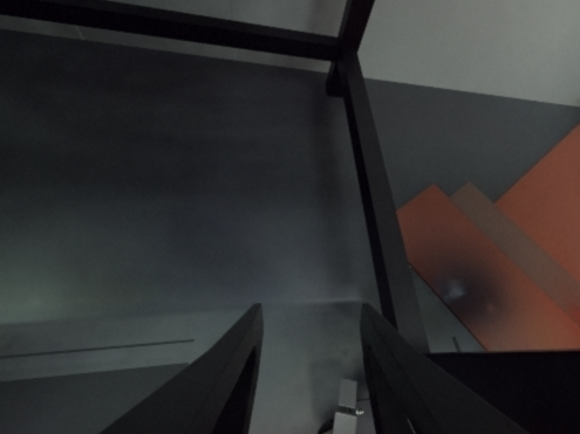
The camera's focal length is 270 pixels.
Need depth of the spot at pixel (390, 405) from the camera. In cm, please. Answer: 8.3 centimeters
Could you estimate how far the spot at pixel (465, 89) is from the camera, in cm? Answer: 85.0 centimeters
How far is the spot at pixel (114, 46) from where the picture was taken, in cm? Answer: 74.8 centimeters
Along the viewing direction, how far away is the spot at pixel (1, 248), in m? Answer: 0.486 meters
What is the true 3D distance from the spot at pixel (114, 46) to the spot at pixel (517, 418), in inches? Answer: 40.7 inches
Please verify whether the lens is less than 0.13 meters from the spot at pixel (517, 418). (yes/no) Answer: no
